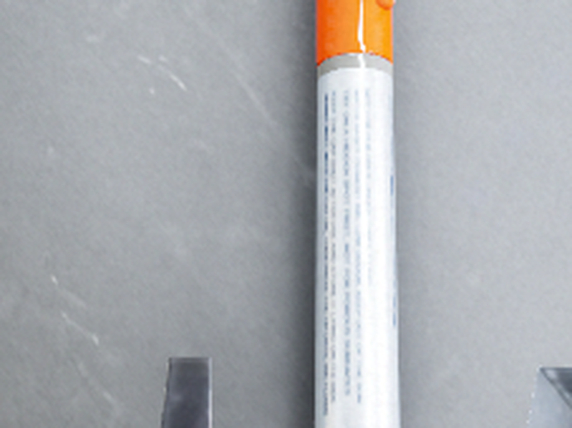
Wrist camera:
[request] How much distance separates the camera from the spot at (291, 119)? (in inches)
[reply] It's 9.5 in away.
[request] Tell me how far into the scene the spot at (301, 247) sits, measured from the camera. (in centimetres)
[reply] Its depth is about 23.4 cm.
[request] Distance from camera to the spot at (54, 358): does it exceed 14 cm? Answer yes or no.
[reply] Yes.
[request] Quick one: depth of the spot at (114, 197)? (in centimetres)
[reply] The depth is 23.4 cm.
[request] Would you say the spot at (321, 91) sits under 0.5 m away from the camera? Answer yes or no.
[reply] Yes.
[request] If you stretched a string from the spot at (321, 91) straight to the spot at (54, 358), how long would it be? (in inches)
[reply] Around 3.5 in, point to point.
